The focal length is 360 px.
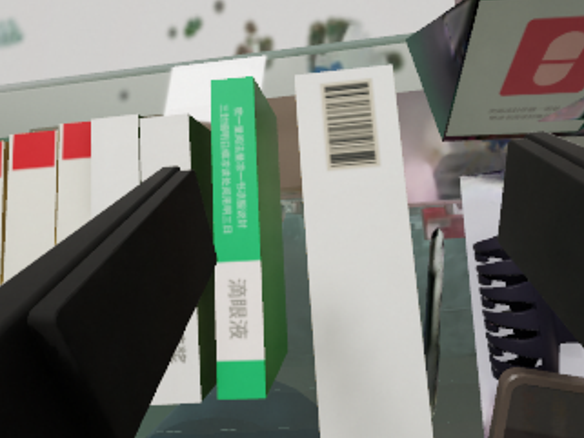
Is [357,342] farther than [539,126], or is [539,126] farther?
[539,126]

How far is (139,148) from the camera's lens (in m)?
0.17

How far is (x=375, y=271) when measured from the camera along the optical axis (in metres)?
0.12

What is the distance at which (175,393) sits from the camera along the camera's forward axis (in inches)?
6.45

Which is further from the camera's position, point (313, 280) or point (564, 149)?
point (313, 280)

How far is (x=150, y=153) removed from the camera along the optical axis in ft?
0.56

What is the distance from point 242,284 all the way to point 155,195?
11.1 centimetres

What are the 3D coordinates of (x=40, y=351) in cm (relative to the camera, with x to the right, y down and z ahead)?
(-2.5, 1.3, 3.9)

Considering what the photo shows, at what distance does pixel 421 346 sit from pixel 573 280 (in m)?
0.08

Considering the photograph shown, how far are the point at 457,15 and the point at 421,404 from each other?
0.16 metres

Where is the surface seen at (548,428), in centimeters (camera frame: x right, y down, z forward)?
(12.0, 9.5, 16.9)

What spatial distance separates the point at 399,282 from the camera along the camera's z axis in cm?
12.3

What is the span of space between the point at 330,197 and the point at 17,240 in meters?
0.16

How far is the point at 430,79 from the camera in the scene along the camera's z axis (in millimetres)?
202

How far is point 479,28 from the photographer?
0.14 meters

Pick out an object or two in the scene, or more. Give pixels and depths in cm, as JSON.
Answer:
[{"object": "white medicine box", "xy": [362, 309], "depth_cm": 12.5}, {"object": "green medicine box", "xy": [242, 137], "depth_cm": 17.0}]

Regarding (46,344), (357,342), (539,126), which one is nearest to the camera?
(46,344)

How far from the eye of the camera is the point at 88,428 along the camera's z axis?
0.148 feet
